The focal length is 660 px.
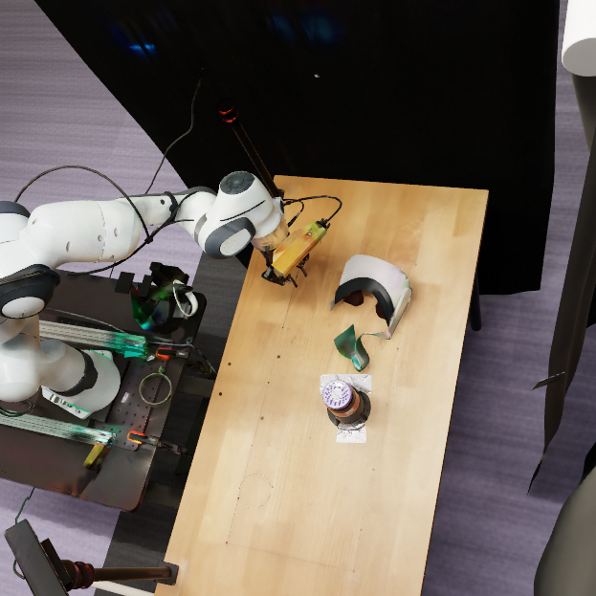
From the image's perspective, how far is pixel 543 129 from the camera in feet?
5.156

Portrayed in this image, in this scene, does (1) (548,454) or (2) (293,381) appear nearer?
(2) (293,381)

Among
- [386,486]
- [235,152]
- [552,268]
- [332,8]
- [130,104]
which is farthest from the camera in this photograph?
[552,268]

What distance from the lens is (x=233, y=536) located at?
4.979 ft

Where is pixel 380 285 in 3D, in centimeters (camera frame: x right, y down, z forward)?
(19.7, -2.9, 157.9)

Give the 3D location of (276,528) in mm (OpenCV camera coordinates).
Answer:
(-48, 528, 1496)

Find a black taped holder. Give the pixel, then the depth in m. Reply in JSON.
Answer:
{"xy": [360, 384], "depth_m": 1.574}

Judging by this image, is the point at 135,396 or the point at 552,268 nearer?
the point at 135,396

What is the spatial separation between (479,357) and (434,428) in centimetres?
97.0

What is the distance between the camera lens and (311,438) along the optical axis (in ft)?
5.104

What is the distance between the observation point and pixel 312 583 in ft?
4.685

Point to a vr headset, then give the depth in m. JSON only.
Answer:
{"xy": [366, 275], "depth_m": 1.598}

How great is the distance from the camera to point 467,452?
226.6cm

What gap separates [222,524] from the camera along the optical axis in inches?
60.47

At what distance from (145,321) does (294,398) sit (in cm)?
49.7

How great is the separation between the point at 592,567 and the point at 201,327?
2.138m

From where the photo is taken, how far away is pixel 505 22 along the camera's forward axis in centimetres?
127.9

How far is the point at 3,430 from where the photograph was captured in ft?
5.996

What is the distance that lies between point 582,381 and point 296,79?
1.444 m
